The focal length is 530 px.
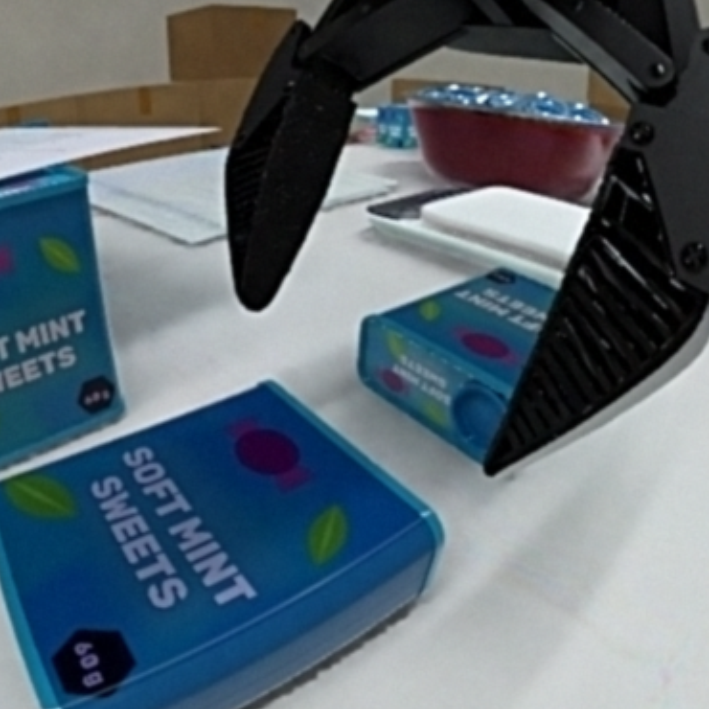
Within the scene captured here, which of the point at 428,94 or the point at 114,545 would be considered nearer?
the point at 114,545

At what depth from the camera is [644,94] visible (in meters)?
0.084

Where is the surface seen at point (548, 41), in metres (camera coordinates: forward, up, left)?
(0.123, 0.085, -0.057)

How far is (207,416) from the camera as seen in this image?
0.154m

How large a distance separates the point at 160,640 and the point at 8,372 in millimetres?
119

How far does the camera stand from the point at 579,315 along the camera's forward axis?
0.089 meters

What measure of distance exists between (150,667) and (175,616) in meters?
0.013

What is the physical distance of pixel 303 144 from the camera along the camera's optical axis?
158 mm

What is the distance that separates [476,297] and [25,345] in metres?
0.190

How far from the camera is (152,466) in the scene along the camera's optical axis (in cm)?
13.3

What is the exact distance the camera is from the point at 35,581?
3.77 inches

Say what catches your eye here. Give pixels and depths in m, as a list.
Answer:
- pale grey sheet (150, 207): 0.465 m

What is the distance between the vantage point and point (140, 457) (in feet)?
0.446

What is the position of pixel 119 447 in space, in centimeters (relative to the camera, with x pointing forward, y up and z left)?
(13.8, -2.7, 6.6)

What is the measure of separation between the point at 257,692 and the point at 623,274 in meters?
0.117

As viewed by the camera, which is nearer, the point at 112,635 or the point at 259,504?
the point at 112,635

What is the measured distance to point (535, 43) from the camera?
5.02 inches

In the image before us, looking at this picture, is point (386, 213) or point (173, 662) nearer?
point (173, 662)
